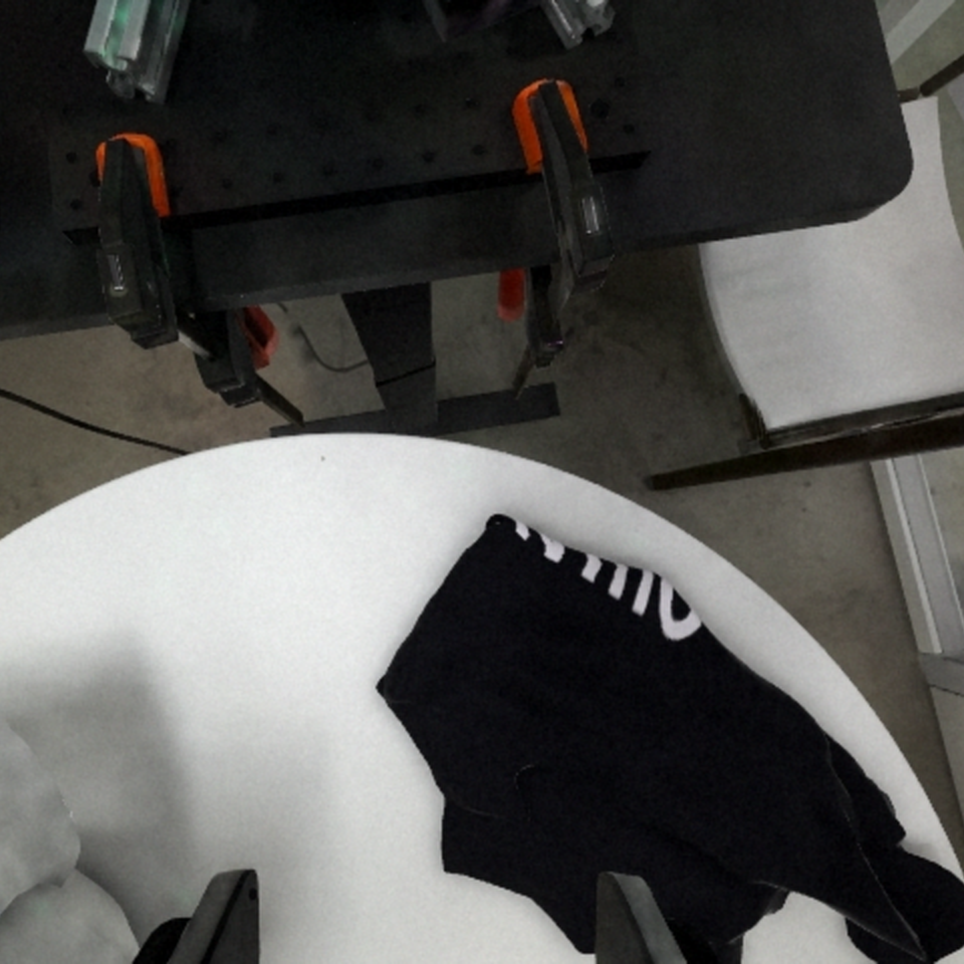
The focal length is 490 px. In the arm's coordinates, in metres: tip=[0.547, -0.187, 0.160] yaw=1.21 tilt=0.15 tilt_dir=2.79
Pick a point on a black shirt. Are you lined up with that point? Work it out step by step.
Black shirt: pixel (744, 814)
Spot straight below the gripper: (432, 626)
Gap right in the image ~ 0.191 m
Gap up in the image ~ -0.110 m
Image right, in the arm's axes = (cos(yaw), sin(yaw)) = (cos(1.21), sin(1.21)) = (0.353, 0.936)
Image up, in the arm's axes = (-sin(yaw), cos(yaw)) = (-0.936, 0.353)
Move = gap right * image right + gap up * image up = 0.191 * (0.353, 0.936) + (-0.110) * (-0.936, 0.353) = (0.170, 0.140) m
New position = tip + move = (0.547, -0.187) + (0.170, 0.140) = (0.717, -0.047) m
Distance to move = sqrt(0.170**2 + 0.140**2) = 0.220 m
Lined up (within 0.02 m)? 0.220 >= 0.02, so no
